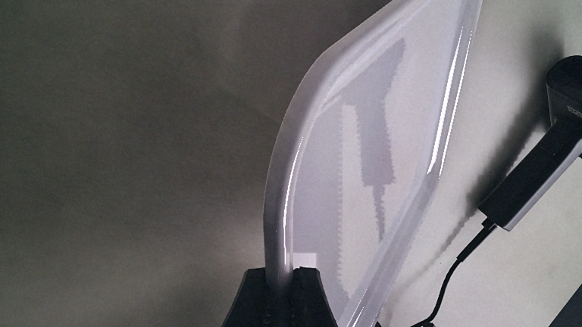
<question>From where this photo was taken, how far away is the black barcode scanner at (521, 179)? Round it. Spell it out.</question>
<answer>Sixteen inches</answer>
<question>From where this photo was taken, how far away is the black scanner cable at (464, 254)? Round it. Spell it out.</question>
<answer>Eighteen inches</answer>
<question>From where this photo was taken, how far away is point (305, 314)? Round it. Spell it out.</question>
<answer>Four inches</answer>
